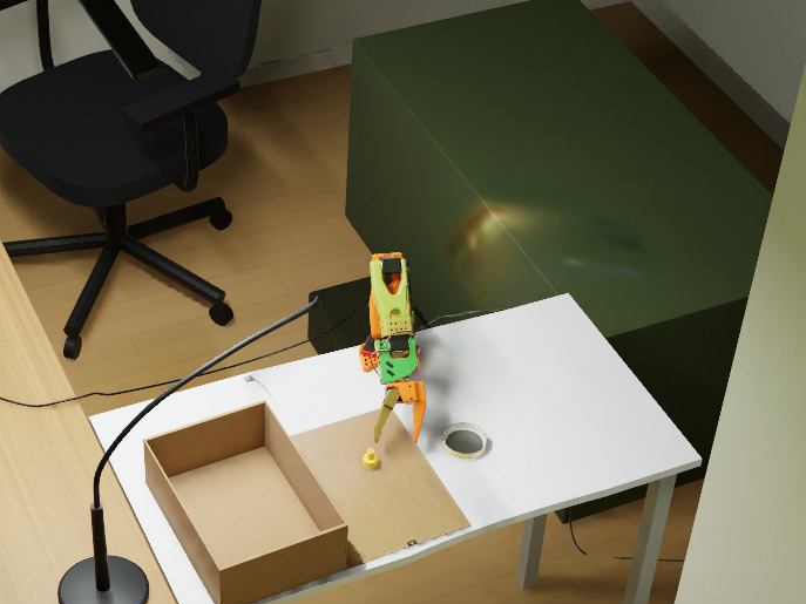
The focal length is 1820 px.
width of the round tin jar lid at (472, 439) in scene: 0.07 metres
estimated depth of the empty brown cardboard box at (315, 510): 2.91 metres
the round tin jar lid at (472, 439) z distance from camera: 3.09 metres
